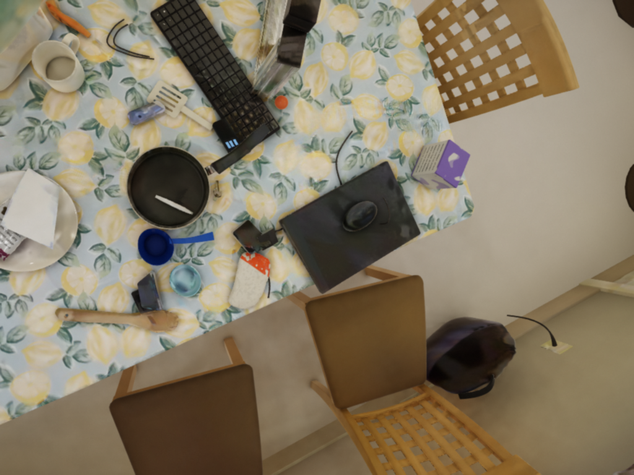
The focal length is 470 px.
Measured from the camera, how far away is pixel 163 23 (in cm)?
109.8

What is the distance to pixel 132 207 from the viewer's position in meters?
1.036

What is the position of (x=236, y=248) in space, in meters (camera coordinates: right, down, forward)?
(-0.204, 0.027, 1.192)

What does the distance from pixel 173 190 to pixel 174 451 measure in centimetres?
85.1

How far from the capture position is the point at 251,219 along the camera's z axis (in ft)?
3.933

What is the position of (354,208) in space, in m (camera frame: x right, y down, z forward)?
(0.098, -0.077, 1.236)

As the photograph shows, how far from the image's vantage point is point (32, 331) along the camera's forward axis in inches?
42.20

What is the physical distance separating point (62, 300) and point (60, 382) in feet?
0.631

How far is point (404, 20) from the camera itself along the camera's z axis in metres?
1.287

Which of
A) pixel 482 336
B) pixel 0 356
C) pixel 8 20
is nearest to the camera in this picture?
pixel 8 20

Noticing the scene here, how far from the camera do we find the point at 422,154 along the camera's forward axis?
1302mm

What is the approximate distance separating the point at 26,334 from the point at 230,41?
2.738 feet

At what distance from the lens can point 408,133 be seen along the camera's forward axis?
1309 millimetres

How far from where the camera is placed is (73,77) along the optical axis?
3.262 feet

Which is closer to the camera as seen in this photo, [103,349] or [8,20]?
[8,20]

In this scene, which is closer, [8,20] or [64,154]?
[8,20]

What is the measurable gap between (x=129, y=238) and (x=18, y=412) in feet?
1.518
